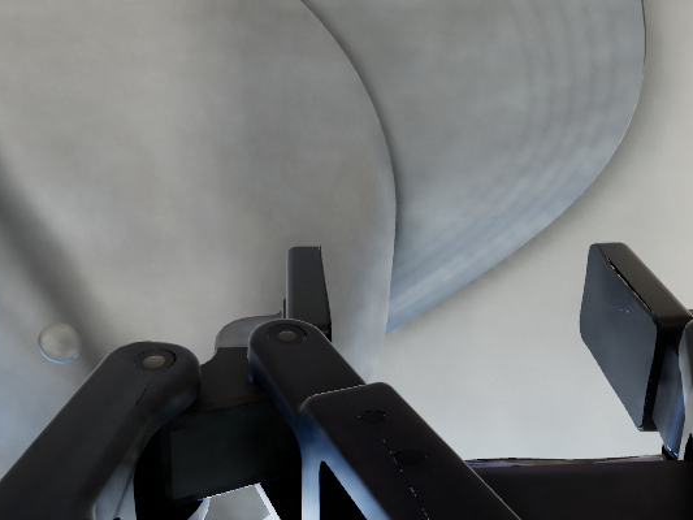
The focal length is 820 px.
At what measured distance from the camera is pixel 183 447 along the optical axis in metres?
0.114

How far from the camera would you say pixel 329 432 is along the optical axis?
0.092 m

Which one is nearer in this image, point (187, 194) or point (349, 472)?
point (349, 472)

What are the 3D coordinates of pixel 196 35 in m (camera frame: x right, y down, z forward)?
(-0.035, -0.052, 0.190)

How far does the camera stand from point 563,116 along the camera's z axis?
225 millimetres

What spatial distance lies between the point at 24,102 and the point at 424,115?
0.098 meters

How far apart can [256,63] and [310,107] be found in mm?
17

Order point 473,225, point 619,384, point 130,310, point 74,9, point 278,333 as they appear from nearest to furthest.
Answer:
point 278,333 < point 619,384 < point 74,9 < point 130,310 < point 473,225

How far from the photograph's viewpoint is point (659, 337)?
0.133m

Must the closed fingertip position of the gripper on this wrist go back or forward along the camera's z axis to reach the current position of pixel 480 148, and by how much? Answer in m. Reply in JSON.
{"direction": "forward", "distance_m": 0.051}

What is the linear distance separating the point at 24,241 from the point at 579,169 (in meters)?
0.154

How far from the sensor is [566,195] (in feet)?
0.809

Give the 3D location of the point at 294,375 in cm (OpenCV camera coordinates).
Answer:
(-0.7, 1.6, 11.0)

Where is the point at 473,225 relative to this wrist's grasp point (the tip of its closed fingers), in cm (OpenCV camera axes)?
(1.6, -1.5, 6.9)

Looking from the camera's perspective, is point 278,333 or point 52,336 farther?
point 52,336

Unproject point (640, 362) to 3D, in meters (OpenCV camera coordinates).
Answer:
(0.050, 0.017, 0.140)

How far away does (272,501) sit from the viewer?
0.396 feet

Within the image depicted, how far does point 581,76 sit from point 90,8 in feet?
0.416

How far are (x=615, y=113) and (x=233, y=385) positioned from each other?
156 mm

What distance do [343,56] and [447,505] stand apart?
143 mm

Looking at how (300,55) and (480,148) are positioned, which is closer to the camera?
(300,55)

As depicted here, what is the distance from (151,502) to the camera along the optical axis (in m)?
0.118

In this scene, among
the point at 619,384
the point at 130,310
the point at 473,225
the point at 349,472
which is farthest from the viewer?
the point at 473,225

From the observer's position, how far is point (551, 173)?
0.237 metres

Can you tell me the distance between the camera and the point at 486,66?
0.210 metres

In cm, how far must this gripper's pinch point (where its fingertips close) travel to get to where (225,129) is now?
6.7

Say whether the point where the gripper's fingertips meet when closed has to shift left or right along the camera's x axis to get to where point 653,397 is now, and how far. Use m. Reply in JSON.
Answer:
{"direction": "right", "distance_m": 0.030}
